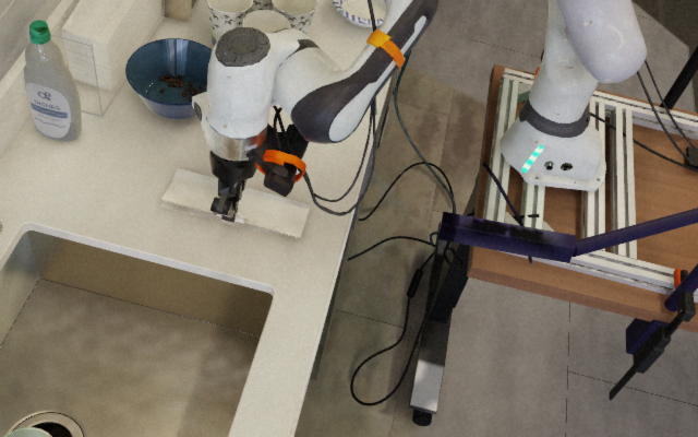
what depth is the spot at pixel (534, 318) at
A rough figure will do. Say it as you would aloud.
eight feet
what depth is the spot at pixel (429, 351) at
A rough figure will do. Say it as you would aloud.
seven feet
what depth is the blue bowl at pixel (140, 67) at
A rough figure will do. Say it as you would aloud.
five feet
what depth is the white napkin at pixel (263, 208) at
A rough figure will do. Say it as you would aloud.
four feet
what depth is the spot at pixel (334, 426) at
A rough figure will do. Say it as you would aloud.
seven feet
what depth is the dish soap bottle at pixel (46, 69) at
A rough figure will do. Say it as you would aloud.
four feet
